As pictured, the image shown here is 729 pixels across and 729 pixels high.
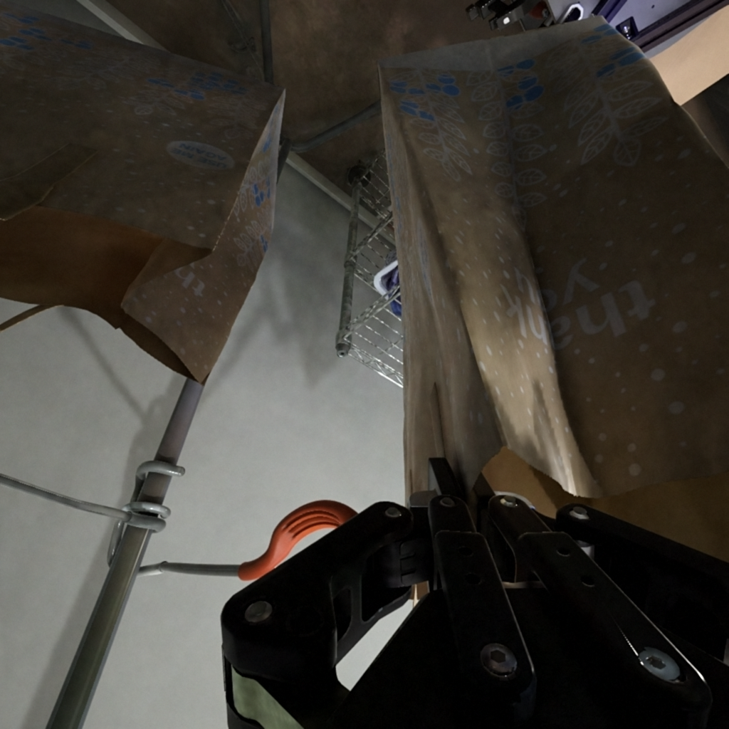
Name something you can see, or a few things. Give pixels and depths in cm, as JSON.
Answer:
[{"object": "brown paper bag", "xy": [119, 169], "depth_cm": 23.1}]

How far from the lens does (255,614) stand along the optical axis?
0.239ft

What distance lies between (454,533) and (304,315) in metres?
0.959

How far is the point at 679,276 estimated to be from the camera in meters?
0.146

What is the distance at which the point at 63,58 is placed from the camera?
1.095 ft

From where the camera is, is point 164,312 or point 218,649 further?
point 218,649

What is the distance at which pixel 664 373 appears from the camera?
0.454ft

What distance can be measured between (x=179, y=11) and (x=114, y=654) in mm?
1601

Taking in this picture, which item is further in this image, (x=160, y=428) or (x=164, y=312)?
(x=160, y=428)

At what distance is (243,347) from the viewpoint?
832 mm

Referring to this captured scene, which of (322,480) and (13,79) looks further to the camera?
(322,480)

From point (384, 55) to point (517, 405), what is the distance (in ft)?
4.857

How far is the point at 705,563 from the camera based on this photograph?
8.9 cm

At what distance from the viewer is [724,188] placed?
144 millimetres

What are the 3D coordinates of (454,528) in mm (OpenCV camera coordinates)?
(25, 45, 102)

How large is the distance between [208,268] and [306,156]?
1323 millimetres

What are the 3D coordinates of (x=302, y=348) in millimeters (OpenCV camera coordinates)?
(-159, -41, 949)

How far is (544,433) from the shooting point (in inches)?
5.32
